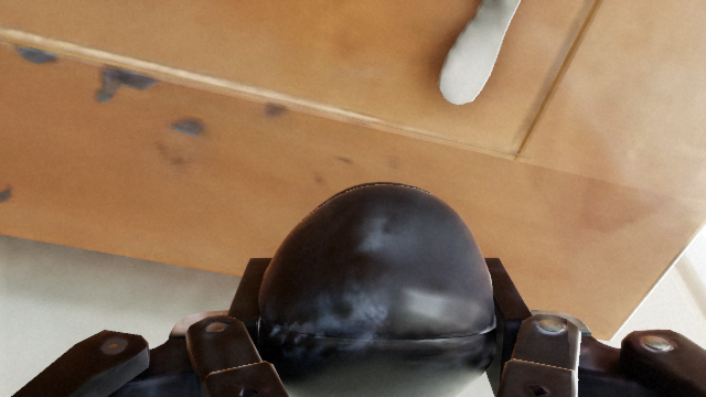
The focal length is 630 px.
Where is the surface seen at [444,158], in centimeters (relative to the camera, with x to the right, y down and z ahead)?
(3.1, -1.4, 21.1)

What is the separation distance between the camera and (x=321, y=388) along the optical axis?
129 mm

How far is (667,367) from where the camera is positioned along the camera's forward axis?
0.111m

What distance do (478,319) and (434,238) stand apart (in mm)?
20

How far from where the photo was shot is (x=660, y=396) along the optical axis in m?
0.116

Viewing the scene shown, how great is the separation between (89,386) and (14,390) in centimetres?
14.8

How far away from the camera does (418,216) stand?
0.145m

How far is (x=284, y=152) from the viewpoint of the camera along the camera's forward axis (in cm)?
20.9

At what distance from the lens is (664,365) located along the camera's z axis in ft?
0.368

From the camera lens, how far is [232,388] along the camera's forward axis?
0.098 metres

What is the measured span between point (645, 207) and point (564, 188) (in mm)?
33

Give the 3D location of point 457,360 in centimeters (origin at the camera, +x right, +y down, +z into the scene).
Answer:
(2.2, 3.4, 13.2)

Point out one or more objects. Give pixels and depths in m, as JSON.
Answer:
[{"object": "metal utensil", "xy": [456, 84], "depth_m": 0.186}]

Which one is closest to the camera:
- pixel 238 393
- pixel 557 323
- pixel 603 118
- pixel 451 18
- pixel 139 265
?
pixel 238 393

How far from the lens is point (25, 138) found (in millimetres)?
204

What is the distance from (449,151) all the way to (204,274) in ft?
0.462

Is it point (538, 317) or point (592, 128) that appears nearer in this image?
point (538, 317)

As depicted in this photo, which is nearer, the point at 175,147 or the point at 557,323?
the point at 557,323
